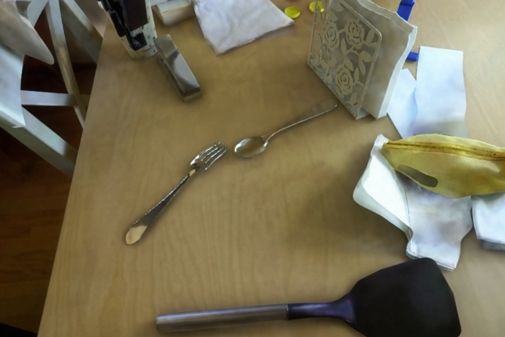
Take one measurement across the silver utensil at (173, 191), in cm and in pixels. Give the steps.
Real size ≈ 20.5 cm
Endpoints: (125, 241), (220, 144)
Size in pixels = √((220 - 125)² + (241 - 144)²) = 136 px
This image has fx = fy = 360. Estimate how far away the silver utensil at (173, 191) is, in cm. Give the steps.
Depth = focal length · real size / size in pixels = 360 · 20.5 / 136 = 54.3 cm
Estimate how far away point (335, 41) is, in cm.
56.0
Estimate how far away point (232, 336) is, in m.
0.437
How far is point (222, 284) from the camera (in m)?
0.470
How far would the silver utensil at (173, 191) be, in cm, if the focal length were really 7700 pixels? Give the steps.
Depth = focal length · real size / size in pixels = 7700 · 20.5 / 136 = 1160.7 cm
